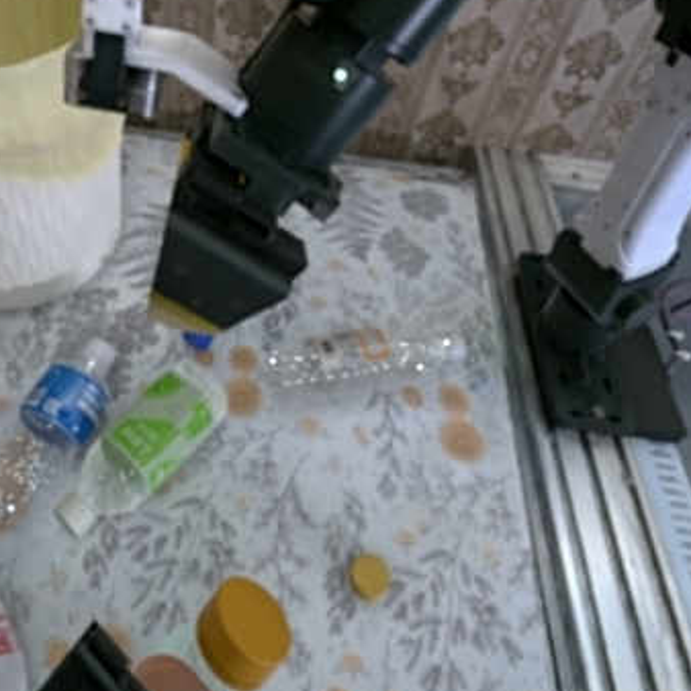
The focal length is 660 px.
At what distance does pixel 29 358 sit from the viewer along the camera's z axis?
0.611m

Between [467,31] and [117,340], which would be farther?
[467,31]

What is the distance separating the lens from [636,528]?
2.152 feet

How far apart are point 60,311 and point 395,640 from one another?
1.336 ft

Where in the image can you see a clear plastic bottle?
(375, 360)

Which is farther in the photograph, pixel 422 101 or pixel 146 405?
pixel 422 101

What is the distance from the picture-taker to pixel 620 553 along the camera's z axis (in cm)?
64.1

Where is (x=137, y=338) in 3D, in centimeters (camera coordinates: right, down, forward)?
(-21.0, -1.1, 64.7)

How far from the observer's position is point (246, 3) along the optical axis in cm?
71.5

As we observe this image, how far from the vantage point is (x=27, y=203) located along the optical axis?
1.683 feet

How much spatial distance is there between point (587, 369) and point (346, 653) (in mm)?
338

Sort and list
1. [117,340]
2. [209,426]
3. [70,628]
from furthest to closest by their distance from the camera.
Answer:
[117,340], [209,426], [70,628]

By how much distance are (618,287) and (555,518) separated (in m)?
0.205

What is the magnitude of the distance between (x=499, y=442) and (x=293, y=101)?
1.573 feet

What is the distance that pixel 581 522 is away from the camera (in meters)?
0.648

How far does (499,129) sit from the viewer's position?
0.889 meters

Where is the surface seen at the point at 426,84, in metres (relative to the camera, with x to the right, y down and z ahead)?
(0.102, -0.340, 0.821)

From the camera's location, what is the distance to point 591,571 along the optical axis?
0.628 m
